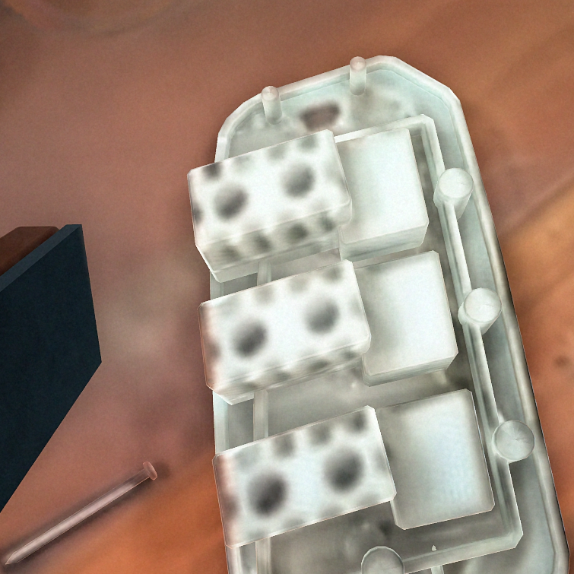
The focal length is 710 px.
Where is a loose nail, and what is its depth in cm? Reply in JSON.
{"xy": [21, 553], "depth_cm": 11.6}
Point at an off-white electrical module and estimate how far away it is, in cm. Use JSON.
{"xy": [309, 354], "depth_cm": 9.4}
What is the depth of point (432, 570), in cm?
10.3
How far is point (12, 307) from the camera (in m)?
0.072
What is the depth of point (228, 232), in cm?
9.9
